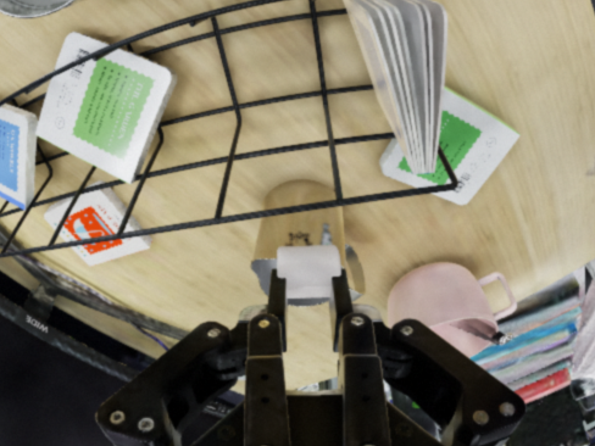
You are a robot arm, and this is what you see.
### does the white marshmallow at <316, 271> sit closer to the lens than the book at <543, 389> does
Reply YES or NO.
YES

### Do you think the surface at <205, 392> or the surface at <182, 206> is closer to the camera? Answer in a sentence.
That would be the surface at <205, 392>.

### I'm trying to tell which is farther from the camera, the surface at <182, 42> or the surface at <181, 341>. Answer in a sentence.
The farther one is the surface at <182, 42>.

